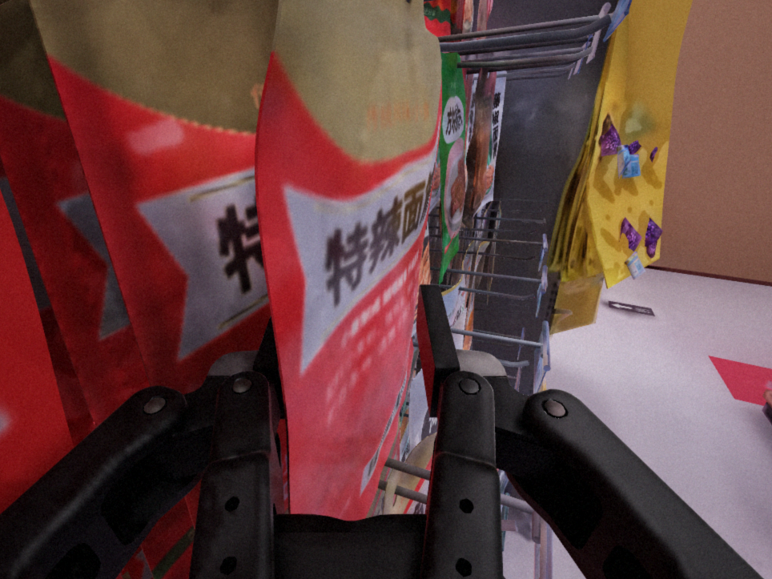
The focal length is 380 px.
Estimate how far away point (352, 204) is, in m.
0.10
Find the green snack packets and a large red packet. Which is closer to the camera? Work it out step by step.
Green snack packets: at (448, 177), depth ≈ 42.7 cm
Large red packet: at (381, 61), depth ≈ 10.9 cm
Comparison: 10.9 < 42.7
Closer: large red packet
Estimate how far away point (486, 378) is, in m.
0.10
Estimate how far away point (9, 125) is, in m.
0.09
